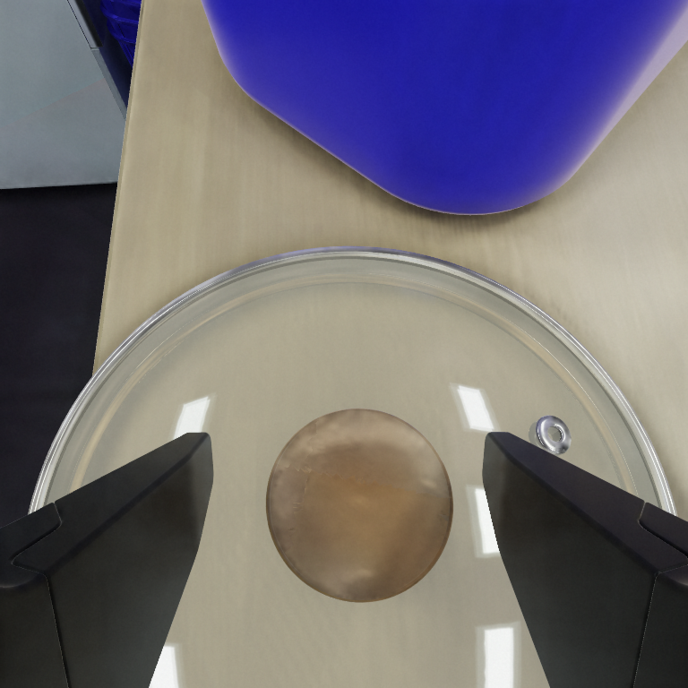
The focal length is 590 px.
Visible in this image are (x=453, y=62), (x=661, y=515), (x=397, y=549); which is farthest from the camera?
(x=453, y=62)

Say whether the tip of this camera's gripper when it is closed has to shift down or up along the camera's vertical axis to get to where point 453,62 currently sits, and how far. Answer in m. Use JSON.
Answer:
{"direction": "up", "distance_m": 0.087}

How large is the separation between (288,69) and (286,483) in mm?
131

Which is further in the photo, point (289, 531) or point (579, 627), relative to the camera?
point (289, 531)

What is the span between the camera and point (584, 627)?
7.3 cm

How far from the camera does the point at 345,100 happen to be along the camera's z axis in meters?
0.172

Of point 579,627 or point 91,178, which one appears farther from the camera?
point 91,178

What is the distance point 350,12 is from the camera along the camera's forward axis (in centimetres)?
14.2

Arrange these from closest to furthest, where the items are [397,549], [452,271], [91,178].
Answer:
[397,549] → [452,271] → [91,178]

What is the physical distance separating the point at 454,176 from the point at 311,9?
60mm

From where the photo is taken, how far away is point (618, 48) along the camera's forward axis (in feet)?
0.432

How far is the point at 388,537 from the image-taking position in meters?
0.106

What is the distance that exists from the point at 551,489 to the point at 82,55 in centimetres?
95.8

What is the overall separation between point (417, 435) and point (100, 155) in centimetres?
107.5

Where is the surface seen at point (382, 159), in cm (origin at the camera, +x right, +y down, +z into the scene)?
(1.2, -5.8, 18.3)

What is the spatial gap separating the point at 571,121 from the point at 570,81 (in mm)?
18

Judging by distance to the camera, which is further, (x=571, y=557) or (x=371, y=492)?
(x=371, y=492)

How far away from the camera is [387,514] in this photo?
0.108 metres

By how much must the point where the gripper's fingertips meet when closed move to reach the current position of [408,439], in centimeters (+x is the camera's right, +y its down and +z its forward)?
(1.2, -0.3, 0.3)

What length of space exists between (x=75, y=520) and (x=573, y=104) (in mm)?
143

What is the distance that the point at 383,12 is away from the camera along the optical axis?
13.5cm

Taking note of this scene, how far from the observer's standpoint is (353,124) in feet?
0.585

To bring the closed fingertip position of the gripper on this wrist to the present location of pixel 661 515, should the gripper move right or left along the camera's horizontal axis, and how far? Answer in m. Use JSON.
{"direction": "right", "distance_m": 0.038}

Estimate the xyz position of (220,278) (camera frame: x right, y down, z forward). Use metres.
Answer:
(-0.038, -0.020, 0.181)

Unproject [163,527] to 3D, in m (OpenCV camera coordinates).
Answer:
(-0.026, 0.027, 0.085)

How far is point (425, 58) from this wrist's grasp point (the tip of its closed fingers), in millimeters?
95

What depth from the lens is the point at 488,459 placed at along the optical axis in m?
0.106
